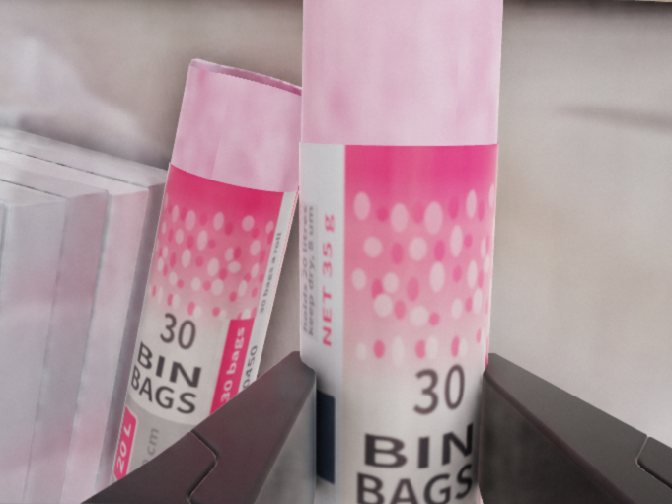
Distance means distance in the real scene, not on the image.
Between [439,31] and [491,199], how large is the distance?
2.3 centimetres

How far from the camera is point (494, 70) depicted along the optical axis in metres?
0.088

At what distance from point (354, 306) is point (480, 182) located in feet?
0.074

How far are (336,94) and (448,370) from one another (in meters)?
0.038

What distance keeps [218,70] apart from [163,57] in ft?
0.110

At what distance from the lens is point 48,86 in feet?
0.521

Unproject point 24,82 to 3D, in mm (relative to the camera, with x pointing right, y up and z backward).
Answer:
(-73, 40, -160)

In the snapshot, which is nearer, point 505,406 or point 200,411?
point 505,406

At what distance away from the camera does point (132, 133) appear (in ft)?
0.520

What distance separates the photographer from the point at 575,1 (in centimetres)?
14.0

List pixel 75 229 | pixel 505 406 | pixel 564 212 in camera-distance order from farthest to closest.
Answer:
1. pixel 564 212
2. pixel 75 229
3. pixel 505 406

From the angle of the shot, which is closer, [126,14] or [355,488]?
[355,488]

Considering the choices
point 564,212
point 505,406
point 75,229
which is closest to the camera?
point 505,406

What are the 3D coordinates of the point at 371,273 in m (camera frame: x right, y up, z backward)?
(0.005, -0.003, -0.087)

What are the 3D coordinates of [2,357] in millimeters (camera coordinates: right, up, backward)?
(-59, -19, -120)

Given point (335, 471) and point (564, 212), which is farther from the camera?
point (564, 212)

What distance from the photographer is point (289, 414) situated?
7.9 centimetres

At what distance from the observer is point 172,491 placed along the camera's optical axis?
0.197 ft

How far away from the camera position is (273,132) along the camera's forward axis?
0.427 ft

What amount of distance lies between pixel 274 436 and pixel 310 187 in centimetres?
3.4

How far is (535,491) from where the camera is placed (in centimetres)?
7.8

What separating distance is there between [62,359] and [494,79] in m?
0.096

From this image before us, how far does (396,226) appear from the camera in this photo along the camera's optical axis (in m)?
0.085
